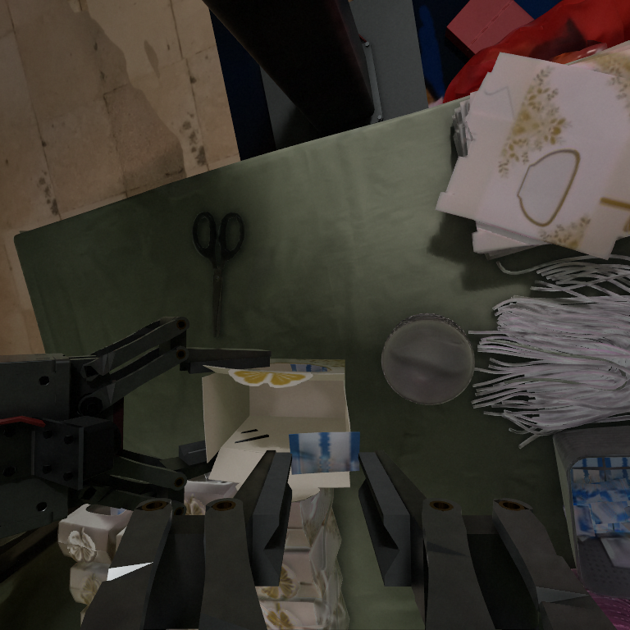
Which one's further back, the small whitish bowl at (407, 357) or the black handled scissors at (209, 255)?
The black handled scissors.
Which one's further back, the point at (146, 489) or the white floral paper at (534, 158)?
The white floral paper at (534, 158).
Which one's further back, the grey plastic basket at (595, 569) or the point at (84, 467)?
The grey plastic basket at (595, 569).
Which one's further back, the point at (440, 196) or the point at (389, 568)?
The point at (440, 196).
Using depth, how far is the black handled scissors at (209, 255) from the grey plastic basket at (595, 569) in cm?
51.6 cm.
